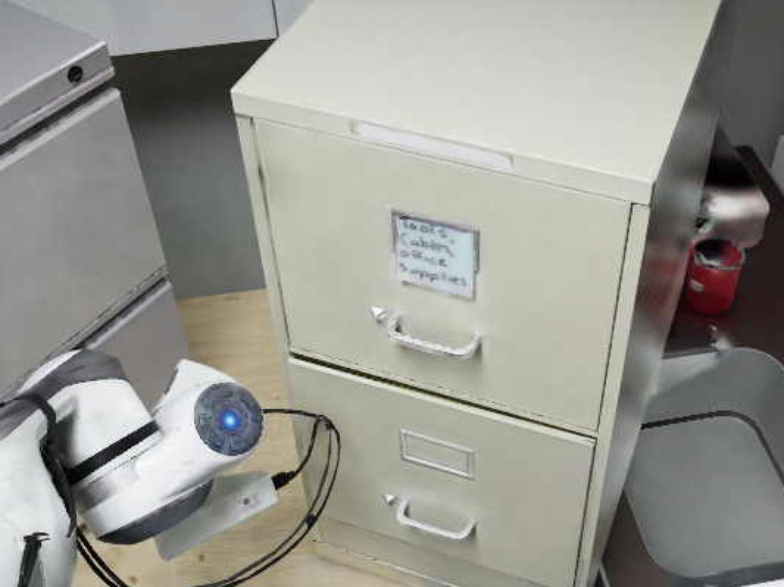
<question>Tell me the distance from the camera to the red tin. Round it. Tell me briefly.</question>
<answer>Looks like 1.7m.</answer>
<question>need distance the red tin at [714, 274] to the paper note at [446, 262]
Round it. Answer in a sentence.</question>
<answer>I get 0.9m.</answer>
<question>Test: the red tin width greater than 0.03m? Write 1 for yes and 0 for no.</question>
<answer>1</answer>
